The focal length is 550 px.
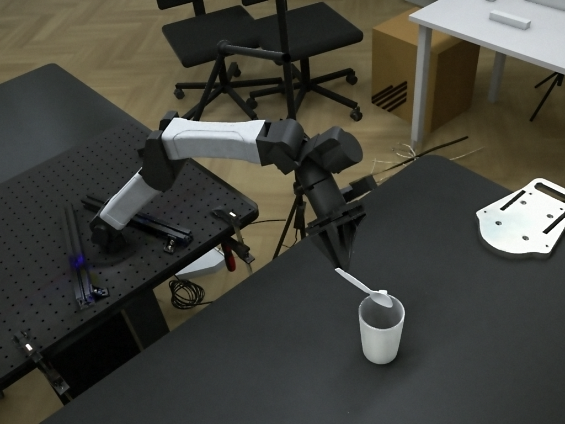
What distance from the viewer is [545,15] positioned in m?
2.138

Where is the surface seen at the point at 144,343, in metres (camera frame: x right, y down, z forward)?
(-0.345, 0.328, 1.365)

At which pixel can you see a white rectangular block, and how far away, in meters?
(524, 22), 2.053 meters

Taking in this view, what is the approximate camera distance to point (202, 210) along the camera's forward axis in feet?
4.411

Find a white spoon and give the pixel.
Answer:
(383,298)

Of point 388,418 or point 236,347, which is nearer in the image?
point 388,418

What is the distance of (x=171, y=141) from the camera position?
964 mm

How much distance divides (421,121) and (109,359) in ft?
5.723

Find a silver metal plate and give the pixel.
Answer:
[543,210]

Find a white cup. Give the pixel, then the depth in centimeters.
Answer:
(377,342), 102.2 centimeters

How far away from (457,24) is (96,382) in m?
1.849

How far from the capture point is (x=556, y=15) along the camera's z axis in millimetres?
2132

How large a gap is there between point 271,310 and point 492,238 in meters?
0.538

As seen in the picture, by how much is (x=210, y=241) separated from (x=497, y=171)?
1.789 metres

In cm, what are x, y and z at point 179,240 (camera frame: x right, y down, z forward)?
(-23.8, 6.5, 125.9)

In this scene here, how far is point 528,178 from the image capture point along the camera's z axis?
99.83 inches

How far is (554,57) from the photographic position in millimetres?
1907

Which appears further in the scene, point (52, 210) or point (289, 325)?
point (52, 210)

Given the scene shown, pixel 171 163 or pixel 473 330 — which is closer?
pixel 171 163

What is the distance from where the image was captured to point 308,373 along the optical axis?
1.085 metres

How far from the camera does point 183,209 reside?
135.3 cm
